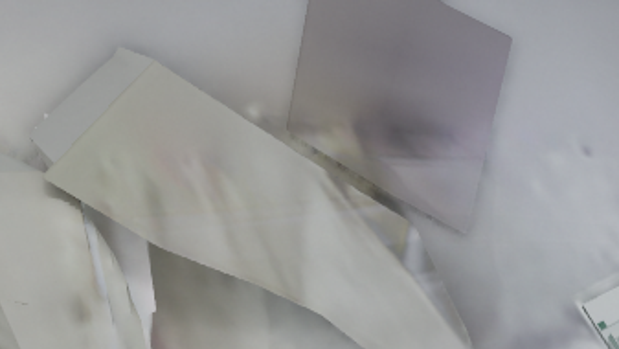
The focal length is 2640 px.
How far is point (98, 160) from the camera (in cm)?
154.2
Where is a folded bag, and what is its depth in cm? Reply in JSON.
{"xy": [52, 326], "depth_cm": 149.8}
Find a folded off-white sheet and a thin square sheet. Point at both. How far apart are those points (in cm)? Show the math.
Folded off-white sheet: pixel (125, 109), depth: about 156.4 cm
Thin square sheet: pixel (417, 87), depth: about 162.7 cm
Gap across the image: about 17.6 cm
Depth gap = 162.7 - 156.4 = 6.3 cm
Straight-line distance = sqrt(gap across the image^2 + depth gap^2) = sqrt(17.6^2 + 6.3^2) = 18.7 cm
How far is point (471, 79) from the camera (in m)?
1.633
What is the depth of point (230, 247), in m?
1.530
